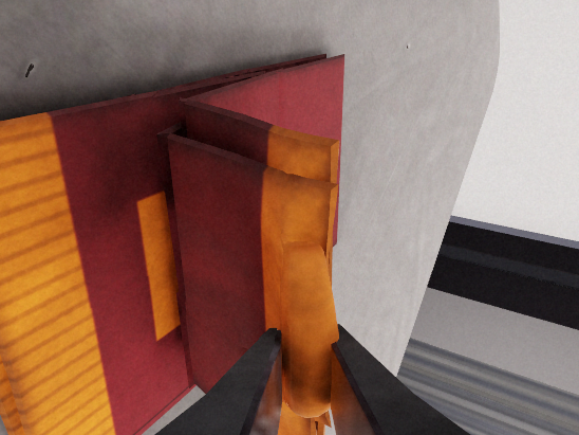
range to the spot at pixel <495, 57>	75 cm
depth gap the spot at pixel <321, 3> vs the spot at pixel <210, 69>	7 cm
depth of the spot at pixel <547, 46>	77 cm
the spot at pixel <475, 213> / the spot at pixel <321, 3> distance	125 cm
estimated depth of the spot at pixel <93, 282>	18 cm
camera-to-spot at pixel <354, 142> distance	38 cm
